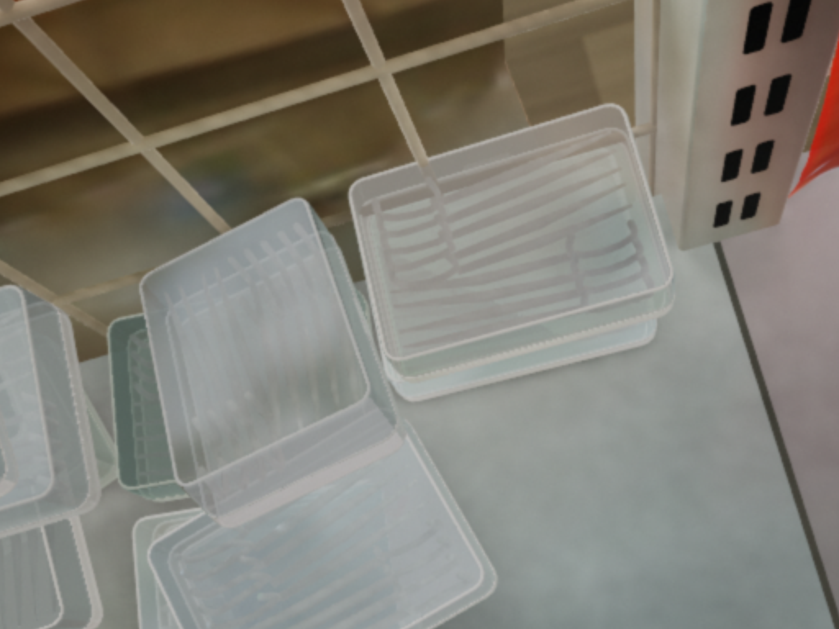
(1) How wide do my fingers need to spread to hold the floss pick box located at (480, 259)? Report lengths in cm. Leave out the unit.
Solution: 7.9
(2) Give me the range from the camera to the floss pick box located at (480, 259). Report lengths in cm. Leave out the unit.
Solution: 30.7
